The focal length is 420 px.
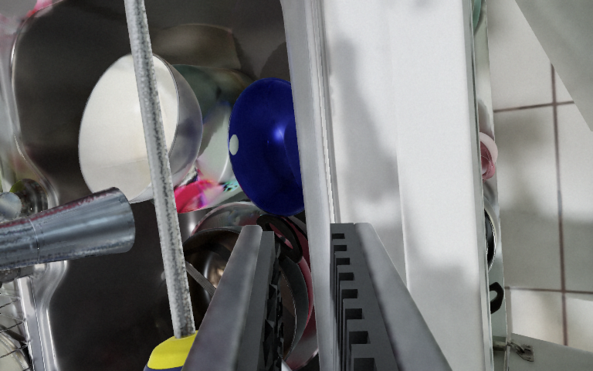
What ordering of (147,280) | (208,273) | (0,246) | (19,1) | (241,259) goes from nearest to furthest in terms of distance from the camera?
1. (241,259)
2. (0,246)
3. (19,1)
4. (208,273)
5. (147,280)

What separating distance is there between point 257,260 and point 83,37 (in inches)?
19.85

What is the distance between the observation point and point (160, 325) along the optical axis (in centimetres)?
58.3

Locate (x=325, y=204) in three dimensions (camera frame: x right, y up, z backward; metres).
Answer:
(0.020, -0.013, -0.284)

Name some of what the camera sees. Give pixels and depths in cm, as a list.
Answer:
- metallic tap (32,245): 24.0 cm
- white handled knife (197,273): 45.7 cm

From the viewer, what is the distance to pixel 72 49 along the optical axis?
0.478m

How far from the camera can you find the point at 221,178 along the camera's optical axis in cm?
44.6

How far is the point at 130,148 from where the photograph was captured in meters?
0.468

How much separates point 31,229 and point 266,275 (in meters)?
0.238

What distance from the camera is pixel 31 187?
43.3cm

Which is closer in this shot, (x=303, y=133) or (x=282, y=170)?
(x=303, y=133)

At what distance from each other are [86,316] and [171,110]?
0.884 ft

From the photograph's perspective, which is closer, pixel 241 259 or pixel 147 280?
pixel 241 259

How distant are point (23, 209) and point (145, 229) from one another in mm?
141

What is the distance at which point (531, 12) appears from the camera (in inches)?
27.37

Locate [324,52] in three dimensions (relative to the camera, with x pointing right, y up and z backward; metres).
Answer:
(0.018, 0.084, -0.264)

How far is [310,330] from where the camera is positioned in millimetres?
509

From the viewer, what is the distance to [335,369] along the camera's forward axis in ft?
0.219
